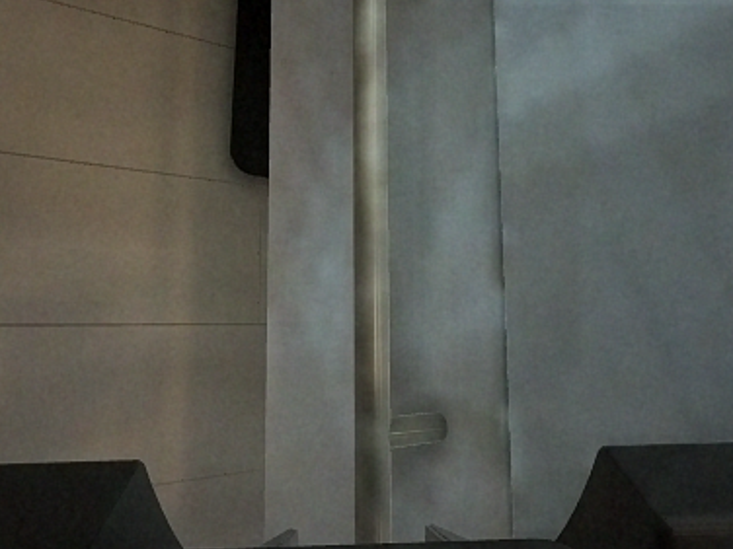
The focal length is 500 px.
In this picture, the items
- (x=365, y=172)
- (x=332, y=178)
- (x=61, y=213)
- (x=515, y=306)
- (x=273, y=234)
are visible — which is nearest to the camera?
(x=515, y=306)

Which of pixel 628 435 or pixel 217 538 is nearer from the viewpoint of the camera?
pixel 628 435

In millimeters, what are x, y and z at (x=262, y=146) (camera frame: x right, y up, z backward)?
(-145, 177, -693)

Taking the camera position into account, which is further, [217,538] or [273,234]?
[217,538]

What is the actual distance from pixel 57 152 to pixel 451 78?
22.50 inches

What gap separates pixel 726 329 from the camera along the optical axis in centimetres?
10.1

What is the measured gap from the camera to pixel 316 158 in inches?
11.48

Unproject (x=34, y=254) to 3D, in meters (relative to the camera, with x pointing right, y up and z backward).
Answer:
(-0.383, 0.023, -0.566)

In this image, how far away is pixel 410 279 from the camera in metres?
0.203

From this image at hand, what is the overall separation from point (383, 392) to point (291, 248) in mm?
174

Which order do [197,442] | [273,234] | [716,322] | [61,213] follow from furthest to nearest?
[197,442]
[61,213]
[273,234]
[716,322]

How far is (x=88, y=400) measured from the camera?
1.905ft

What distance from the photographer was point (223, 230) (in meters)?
0.679

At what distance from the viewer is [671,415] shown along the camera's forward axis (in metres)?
0.110

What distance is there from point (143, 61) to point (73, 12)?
0.302 ft

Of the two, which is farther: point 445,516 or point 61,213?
point 61,213

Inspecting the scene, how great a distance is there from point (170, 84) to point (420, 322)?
60.9 centimetres

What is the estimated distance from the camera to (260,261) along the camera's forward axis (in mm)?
701

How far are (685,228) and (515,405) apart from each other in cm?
6.6

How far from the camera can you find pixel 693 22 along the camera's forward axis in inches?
4.31

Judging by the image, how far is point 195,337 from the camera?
648 mm

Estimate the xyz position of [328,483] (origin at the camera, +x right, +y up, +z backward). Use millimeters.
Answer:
(-20, -109, -259)

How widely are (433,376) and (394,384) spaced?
0.027 meters
